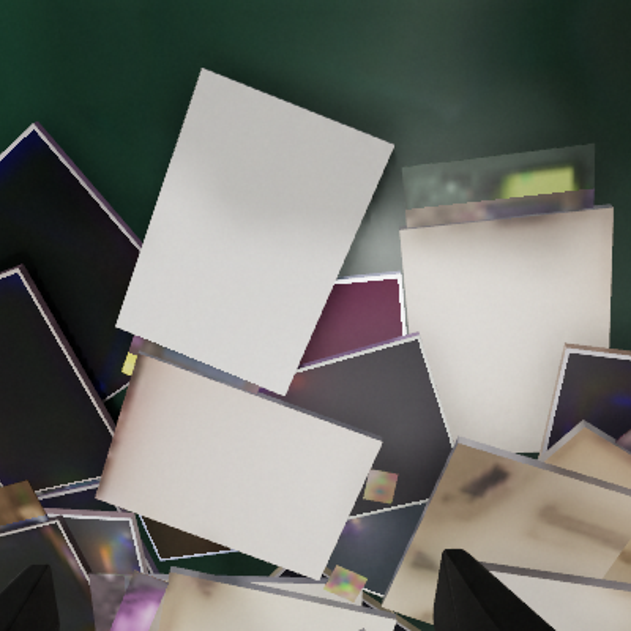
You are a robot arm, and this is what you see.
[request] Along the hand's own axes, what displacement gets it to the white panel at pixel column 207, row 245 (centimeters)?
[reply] left 0.8, up 2.4, forward 7.8
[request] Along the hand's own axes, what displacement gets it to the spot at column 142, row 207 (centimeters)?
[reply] left 2.4, up 2.9, forward 8.9
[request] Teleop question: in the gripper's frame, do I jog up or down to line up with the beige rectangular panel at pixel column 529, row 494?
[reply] down
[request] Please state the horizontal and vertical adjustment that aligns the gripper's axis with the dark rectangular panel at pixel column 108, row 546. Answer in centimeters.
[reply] left 3.9, down 6.9
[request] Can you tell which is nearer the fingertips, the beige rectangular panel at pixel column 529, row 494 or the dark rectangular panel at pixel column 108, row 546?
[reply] beige rectangular panel
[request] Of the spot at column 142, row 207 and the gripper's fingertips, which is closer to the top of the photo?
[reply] the spot at column 142, row 207
